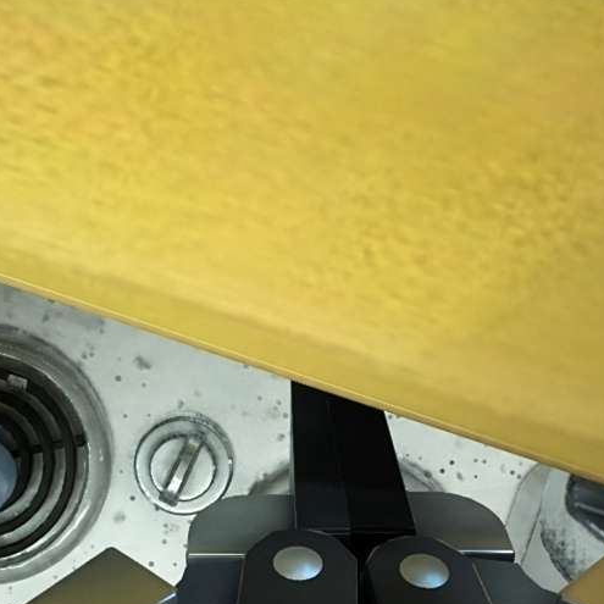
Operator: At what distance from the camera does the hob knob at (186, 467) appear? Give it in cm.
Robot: It's 49.5cm away.
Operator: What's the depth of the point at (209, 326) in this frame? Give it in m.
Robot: Roughly 0.099m from the viewpoint.
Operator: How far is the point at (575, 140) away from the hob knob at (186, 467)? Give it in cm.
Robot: approx 41.6cm
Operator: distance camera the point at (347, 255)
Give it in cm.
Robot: Roughly 10.0cm.
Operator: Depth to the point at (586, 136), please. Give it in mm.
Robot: The point at (586, 136) sits about 102mm away.
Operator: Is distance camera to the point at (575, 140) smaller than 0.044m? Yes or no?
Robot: No.
